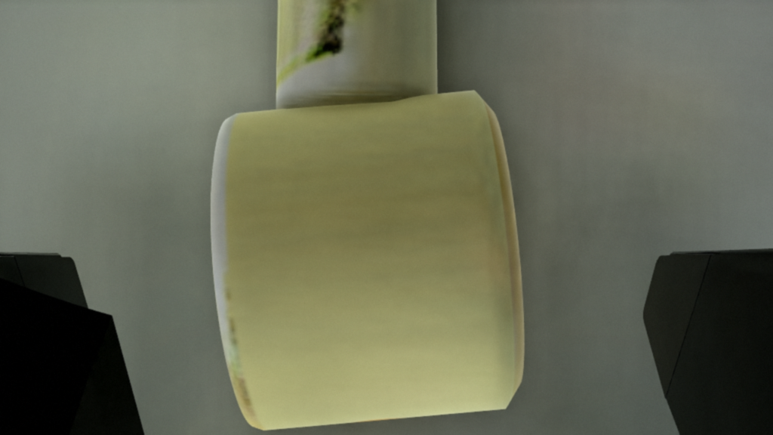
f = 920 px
Query: Could you tell me how far to the left or right the spot at pixel (334, 334) is from the fingers (m)?
Result: left by 0.005
Query: Please identify which of the spot at pixel (432, 44) and the spot at pixel (412, 236) is closest to the gripper fingertips.
Result: spot at pixel (412, 236)
Query: What forward distance along the tool axis separates the fingertips from the spot at pixel (334, 334) (m)? Number only.
Result: 0.011
